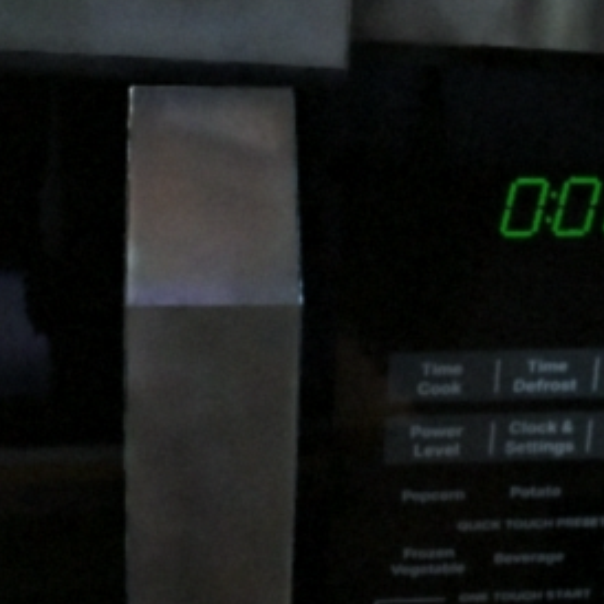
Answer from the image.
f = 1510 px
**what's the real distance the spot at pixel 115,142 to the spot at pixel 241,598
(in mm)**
They're about 71 millimeters apart.

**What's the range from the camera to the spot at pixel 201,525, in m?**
Looks like 0.211 meters.

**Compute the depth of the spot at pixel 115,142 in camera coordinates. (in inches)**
The camera is 9.0 inches from the spot at pixel 115,142.

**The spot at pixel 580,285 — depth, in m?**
Estimated at 0.276 meters.

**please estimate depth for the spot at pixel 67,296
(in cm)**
The camera is 23.6 centimeters from the spot at pixel 67,296.

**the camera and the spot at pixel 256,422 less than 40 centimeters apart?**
Yes.

